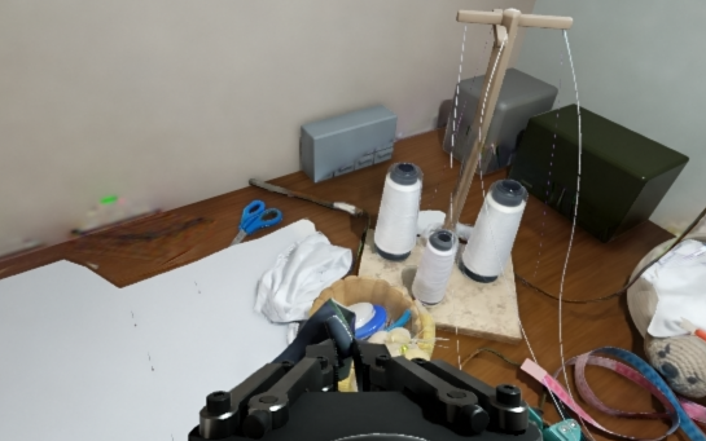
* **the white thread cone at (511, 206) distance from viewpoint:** 0.590 metres
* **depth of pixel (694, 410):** 0.556 metres
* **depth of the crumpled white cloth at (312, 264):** 0.665 metres
